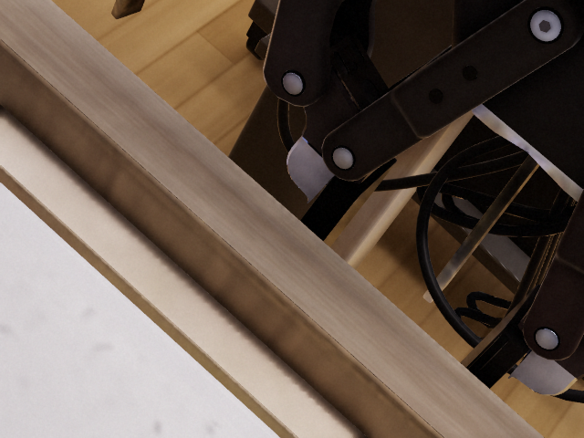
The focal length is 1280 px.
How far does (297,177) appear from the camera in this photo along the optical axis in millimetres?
287

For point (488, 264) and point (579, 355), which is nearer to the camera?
point (579, 355)

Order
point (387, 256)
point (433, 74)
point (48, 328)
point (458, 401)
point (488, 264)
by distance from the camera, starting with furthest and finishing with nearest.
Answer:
point (387, 256) > point (488, 264) > point (458, 401) > point (433, 74) > point (48, 328)

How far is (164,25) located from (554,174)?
3.936 ft

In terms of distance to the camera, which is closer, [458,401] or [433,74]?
[433,74]

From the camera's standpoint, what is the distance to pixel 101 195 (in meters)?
0.287

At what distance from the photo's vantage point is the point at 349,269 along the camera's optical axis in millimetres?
278

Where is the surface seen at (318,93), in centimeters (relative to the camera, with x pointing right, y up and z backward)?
(0.6, 2.6, -26.9)

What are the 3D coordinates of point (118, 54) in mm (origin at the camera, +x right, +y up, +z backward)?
(-186, 176, -1372)

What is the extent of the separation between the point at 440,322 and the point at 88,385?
1158mm

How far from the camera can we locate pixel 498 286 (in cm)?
138.4

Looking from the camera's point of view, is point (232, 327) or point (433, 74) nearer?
point (433, 74)

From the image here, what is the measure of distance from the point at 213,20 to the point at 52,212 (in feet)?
3.912

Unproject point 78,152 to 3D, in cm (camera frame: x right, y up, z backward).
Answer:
(-4.7, 1.5, -28.3)

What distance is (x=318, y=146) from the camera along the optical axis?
280 mm

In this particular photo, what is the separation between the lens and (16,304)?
0.192m

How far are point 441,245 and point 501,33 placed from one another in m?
1.157

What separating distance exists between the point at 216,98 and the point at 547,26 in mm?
1167

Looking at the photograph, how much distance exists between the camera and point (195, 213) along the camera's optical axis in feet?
0.890

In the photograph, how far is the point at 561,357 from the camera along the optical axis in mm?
266

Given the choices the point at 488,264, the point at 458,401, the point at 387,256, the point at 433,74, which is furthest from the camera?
the point at 387,256

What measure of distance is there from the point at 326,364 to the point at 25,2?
105mm

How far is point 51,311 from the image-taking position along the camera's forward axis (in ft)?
0.633
